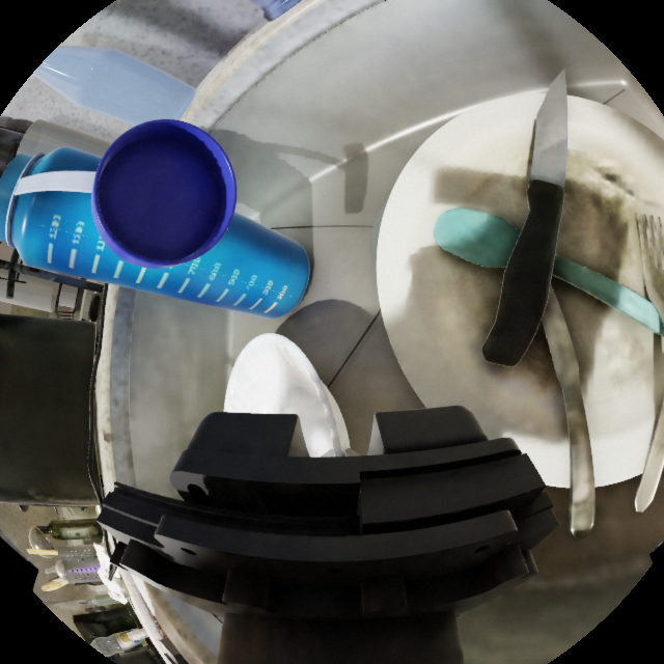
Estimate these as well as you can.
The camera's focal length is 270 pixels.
Input: the depth at the teal spoon seen at (495, 243)?
Output: 14.8cm
Input: Give the 3D distance separating the teal spoon seen at (495, 243) and the black handled knife seen at (544, 208).
Output: 4.2cm
Input: Checking: how far is the black handled knife seen at (544, 208) from my camera right now?
Output: 11.0cm
Input: Need depth of the point at (358, 45) from the camera.
Output: 12.4cm
Input: Would you say the point at (338, 57) sits under 9cm away from the camera?
Output: no
Input: Would you say the point at (581, 246) or the pale blue bottle seen at (132, 101) is farther from the camera?
Output: the pale blue bottle seen at (132, 101)
Input: Determine whether the metal utensil seen at (582, 480) is located at a distance greater than 3.7cm from the camera.
Output: yes
